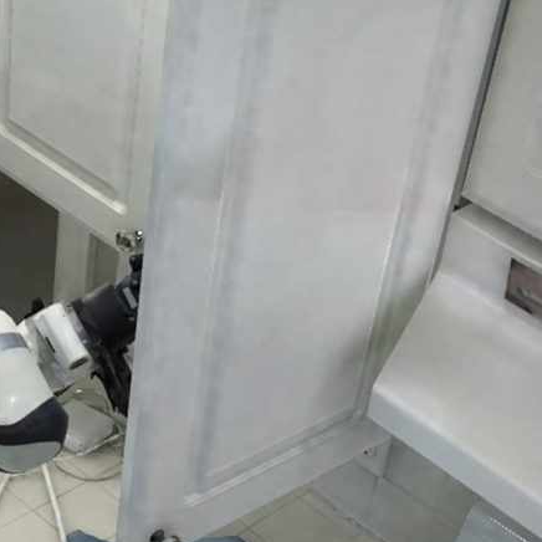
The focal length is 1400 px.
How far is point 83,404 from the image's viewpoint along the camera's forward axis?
216.8cm

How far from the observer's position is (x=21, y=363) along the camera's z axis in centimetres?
146.5

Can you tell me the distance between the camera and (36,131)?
1.79 m

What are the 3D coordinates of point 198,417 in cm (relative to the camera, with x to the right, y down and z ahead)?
(-6.5, 13.0, 124.6)

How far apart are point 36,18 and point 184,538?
705mm

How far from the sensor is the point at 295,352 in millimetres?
1296

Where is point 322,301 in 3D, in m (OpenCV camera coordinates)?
(0.047, 0.028, 1.286)

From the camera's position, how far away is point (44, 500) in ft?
6.63

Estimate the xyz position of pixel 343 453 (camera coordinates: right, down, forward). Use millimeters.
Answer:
(76, 191, 1457)

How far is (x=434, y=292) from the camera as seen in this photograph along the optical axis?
1.36m

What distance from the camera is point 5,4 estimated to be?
1755mm

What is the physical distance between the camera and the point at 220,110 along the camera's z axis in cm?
106.1

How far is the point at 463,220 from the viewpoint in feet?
4.40
